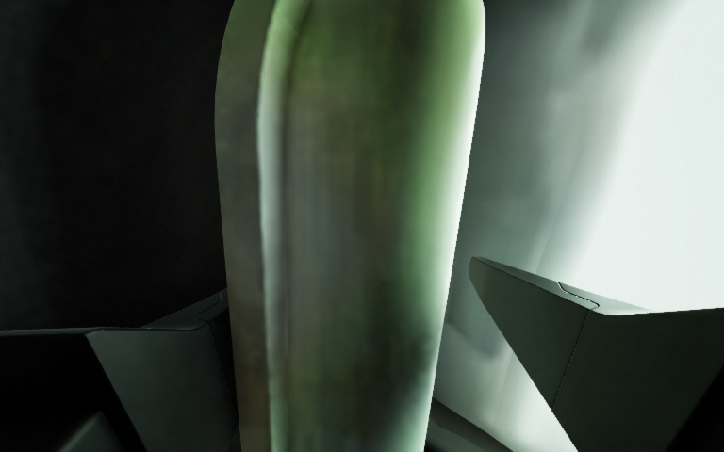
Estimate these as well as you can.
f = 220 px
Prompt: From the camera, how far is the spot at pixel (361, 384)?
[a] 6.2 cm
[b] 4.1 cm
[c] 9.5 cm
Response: [a] 6.2 cm

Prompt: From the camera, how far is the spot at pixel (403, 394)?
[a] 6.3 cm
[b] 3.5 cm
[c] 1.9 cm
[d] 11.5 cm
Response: [a] 6.3 cm

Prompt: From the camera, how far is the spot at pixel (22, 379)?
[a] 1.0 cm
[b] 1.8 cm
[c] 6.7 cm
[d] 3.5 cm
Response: [d] 3.5 cm

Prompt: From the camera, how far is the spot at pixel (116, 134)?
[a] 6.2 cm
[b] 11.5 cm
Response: [a] 6.2 cm

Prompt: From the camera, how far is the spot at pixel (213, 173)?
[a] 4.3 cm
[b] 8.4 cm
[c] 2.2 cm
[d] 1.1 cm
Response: [b] 8.4 cm

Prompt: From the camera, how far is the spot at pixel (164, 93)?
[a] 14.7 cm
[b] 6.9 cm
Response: [b] 6.9 cm

